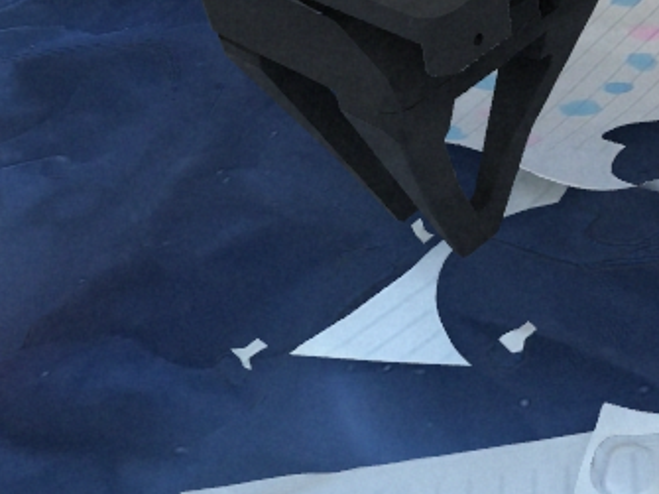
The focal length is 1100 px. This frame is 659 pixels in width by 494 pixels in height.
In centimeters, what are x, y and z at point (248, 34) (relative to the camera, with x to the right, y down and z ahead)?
(-1.9, -5.0, 26.4)

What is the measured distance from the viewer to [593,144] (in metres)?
0.32

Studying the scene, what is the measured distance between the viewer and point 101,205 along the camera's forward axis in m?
0.38

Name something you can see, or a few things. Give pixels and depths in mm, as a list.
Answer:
- curved edge paper scrap (396, 308): 312 mm

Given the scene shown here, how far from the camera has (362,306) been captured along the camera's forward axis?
31.5 cm

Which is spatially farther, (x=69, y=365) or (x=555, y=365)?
(x=69, y=365)

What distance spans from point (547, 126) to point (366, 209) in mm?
61

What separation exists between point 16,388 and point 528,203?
162mm

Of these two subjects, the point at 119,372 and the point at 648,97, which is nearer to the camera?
the point at 119,372

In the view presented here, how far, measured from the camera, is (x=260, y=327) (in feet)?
1.06

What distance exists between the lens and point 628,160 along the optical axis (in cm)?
33.8

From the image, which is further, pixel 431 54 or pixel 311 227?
pixel 311 227

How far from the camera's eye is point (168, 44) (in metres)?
0.45

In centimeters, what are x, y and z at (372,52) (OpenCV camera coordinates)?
(0.9, -4.0, 23.1)

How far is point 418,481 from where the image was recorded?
26.8cm

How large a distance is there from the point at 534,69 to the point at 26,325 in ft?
0.58

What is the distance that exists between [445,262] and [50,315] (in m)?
0.13

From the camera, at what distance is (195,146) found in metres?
0.40
